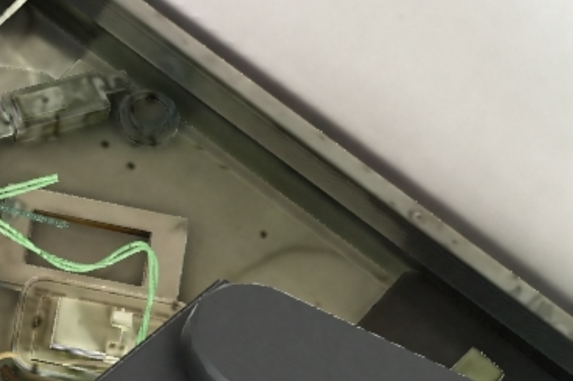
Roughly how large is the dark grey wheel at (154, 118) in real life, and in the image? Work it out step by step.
True size ≈ 3.8 cm
Edge pixels: (118, 118), (179, 118)
Apparent size = 179 - 118 = 61 px
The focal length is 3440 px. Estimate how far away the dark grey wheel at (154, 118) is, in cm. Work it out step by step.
Distance = focal length · true size / apparent size = 3440 · 3.8 / 61 = 214.3 cm
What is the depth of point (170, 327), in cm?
173.3
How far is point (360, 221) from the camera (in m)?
2.120
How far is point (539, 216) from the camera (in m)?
2.025
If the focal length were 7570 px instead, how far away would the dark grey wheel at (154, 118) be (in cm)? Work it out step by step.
Distance = focal length · true size / apparent size = 7570 · 3.8 / 61 = 471.6 cm
